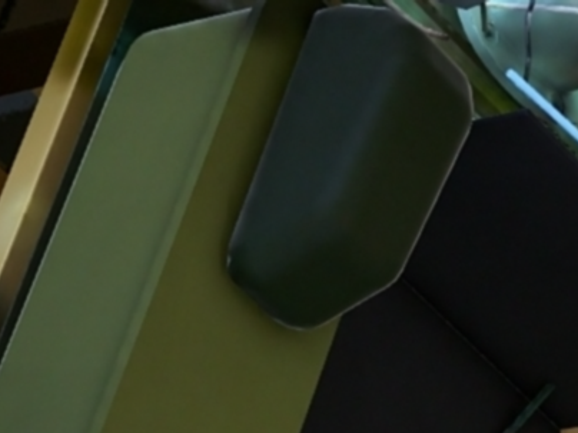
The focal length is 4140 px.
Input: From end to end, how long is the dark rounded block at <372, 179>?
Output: Approx. 0.20 metres.
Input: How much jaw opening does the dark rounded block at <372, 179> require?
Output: Approx. 0.11 metres.
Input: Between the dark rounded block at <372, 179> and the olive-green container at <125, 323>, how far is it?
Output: Approx. 0.17 metres.
